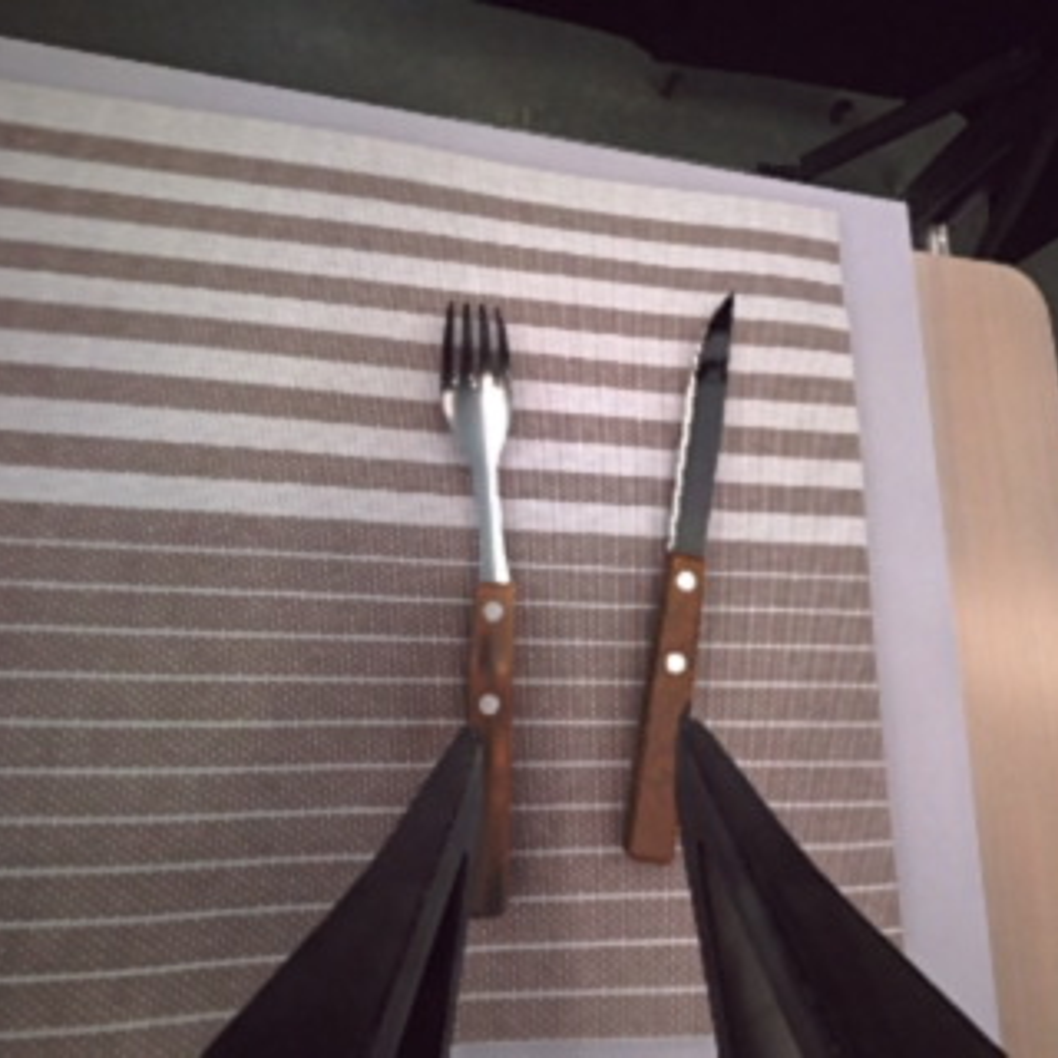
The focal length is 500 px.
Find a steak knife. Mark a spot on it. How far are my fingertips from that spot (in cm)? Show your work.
Where the fingertips would meet: pixel (579, 743), depth ≈ 9.7 cm
Steak knife: pixel (656, 768), depth ≈ 15.7 cm
Ahead = object depth − fingertip depth = 15.7 − 9.7 = 6.0 cm
Right of the fingertips ≈ 2.6 cm
Down from the fingertips ≈ 3.4 cm
Total distance = √(ahead² + right² + down²) = √(6.0² + 2.6² + 3.4²) = 7.4 cm
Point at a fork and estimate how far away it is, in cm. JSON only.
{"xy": [494, 659], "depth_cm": 15.3}
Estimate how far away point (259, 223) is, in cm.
18.1
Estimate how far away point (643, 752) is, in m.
0.158
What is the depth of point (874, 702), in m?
0.181
